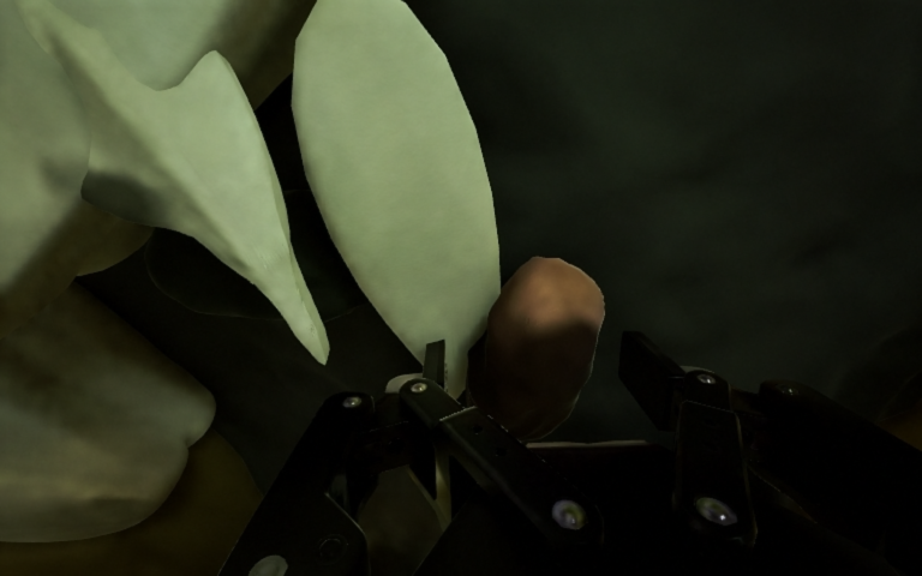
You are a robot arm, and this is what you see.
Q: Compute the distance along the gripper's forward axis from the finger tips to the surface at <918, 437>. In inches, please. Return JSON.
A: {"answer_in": 1.8}
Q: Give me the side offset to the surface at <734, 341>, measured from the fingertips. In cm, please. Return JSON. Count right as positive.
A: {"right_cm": 10.8}
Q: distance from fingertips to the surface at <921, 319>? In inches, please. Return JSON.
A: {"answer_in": 8.4}
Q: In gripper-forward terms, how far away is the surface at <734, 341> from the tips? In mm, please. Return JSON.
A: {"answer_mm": 24}
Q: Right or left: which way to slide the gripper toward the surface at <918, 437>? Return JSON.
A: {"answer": "right"}
